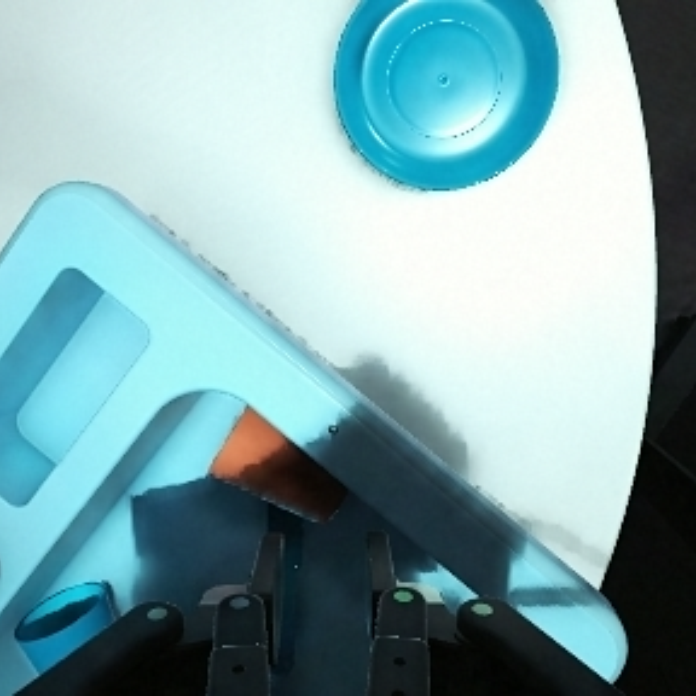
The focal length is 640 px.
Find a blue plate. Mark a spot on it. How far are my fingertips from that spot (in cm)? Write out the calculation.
Where the fingertips would meet: at (326, 562), depth ~ 20.3 cm
Blue plate: at (489, 59), depth ~ 28.5 cm
Forward = object depth - fingertip depth = 28.5 - 20.3 = 8.2 cm
Right of the fingertips ~ 7.1 cm
Down from the fingertips ~ -19.8 cm
Straight-line distance = sqrt(forward**2 + right**2 + down**2) = sqrt(8.2**2 + 7.1**2 + (-19.8)**2) = 22.6 cm
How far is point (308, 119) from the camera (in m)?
0.302
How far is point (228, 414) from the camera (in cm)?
28.9
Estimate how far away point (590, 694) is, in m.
0.124
